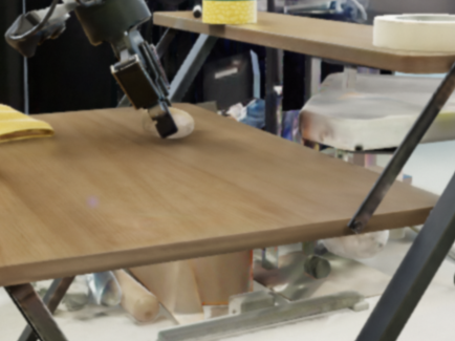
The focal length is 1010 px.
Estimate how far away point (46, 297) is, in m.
1.43
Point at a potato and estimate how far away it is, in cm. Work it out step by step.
Position in the image: (182, 125)
Edge pixels: (180, 110), (180, 137)
Size in pixels = 137 − 110 = 27 px
Physical size ≈ 3.1 cm
Depth = focal length × physical size / size in pixels = 1010 × 3.1 / 27 = 116.0 cm
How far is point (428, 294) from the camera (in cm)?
267.8
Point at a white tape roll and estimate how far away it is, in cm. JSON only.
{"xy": [402, 28], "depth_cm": 85.8}
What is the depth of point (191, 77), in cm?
142.8
